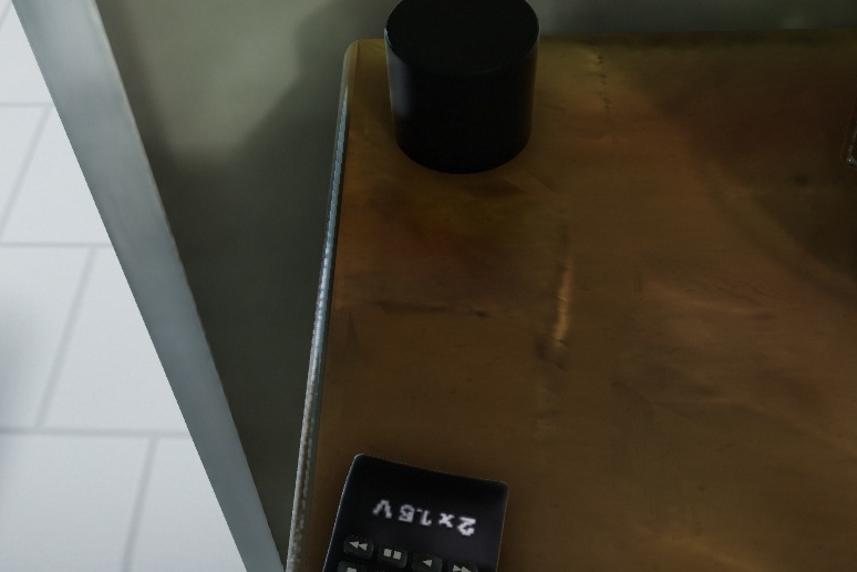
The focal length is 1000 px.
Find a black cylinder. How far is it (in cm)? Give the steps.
Position in the image: (436, 102)
Edges: (388, 77), (535, 77)
Size in pixels = 535 - 388 = 147 px
Physical size: about 5.2 cm
Distance from the camera = focal length * physical size / size in pixels = 1000 * 5.2 / 147 = 35.4 cm
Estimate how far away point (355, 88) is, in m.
0.413
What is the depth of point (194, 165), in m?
0.535
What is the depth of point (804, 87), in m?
0.394
